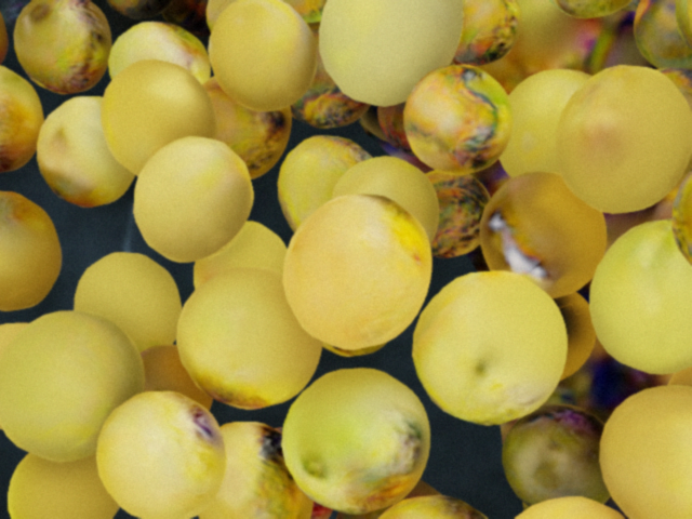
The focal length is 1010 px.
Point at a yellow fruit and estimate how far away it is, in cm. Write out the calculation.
Location: (271, 47)
Edges: (208, 55), (316, 55)
Size in the image = 316 - 208 = 108 px
Physical size ≈ 2.9 cm
Distance = focal length * physical size / size in the image = 1010 * 2.9 / 108 = 27.1 cm
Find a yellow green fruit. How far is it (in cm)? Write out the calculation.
Location: (94, 366)
Edges: (16, 444), (112, 321)
Size in the image = sqrt((112 - 16)^2 + (444 - 321)^2) = 156 px
Physical size ≈ 3.6 cm
Distance = focal length * physical size / size in the image = 1010 * 3.6 / 156 = 23.3 cm
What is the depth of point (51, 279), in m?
0.276
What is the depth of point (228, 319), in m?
0.229
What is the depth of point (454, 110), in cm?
24.5
